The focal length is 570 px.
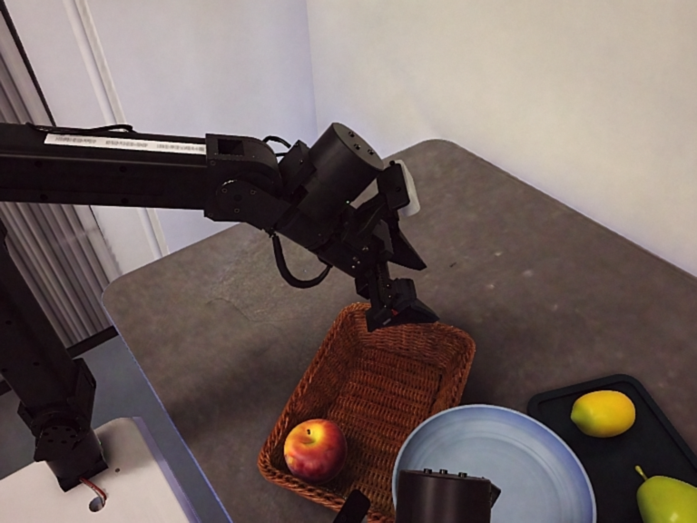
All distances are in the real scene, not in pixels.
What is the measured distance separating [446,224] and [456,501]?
745mm

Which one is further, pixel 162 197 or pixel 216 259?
pixel 216 259

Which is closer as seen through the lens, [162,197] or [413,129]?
[162,197]

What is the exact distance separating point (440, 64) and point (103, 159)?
2.993 ft

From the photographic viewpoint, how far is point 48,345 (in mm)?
581

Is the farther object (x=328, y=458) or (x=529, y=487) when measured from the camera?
(x=328, y=458)

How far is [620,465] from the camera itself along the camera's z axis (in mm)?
685

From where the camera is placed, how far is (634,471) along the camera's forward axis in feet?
2.226

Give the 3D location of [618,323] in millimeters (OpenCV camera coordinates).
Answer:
(404, 93, 854)

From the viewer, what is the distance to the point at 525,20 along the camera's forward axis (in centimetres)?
98.3

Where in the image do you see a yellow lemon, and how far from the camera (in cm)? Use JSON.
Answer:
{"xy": [603, 414], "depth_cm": 68.1}

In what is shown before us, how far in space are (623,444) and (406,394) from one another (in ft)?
0.900

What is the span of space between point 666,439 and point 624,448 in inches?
2.21

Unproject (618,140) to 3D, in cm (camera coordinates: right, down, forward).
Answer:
(44.1, -19.8, 93.0)

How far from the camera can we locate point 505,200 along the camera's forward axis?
3.593 feet

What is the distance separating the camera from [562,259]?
964 mm

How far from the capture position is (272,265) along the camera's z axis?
99.5 centimetres

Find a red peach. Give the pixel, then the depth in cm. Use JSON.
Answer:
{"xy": [312, 444], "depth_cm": 64.6}

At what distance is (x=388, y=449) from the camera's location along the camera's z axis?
0.707m
